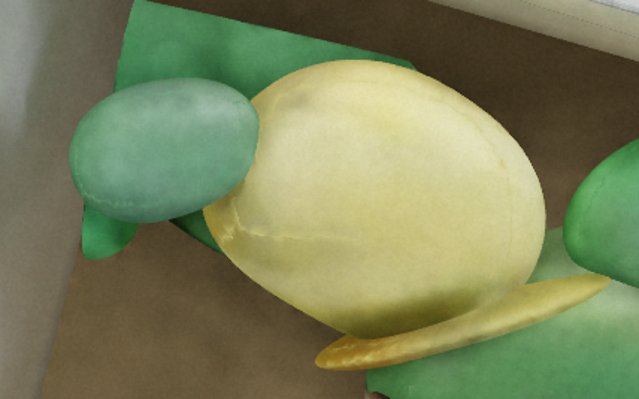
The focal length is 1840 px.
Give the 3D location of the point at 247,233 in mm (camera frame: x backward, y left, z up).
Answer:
(-155, 6, -3)

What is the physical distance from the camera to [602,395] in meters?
0.150

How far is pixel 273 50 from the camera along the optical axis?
0.532ft

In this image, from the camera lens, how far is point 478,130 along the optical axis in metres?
0.148

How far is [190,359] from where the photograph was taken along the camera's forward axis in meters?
0.214

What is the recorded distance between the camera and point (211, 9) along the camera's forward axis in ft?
0.675

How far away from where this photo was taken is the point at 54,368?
0.215 meters

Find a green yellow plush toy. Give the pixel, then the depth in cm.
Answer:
[426,235], 14.9 cm

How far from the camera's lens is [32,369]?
20.9 cm

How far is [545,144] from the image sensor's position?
20.6cm
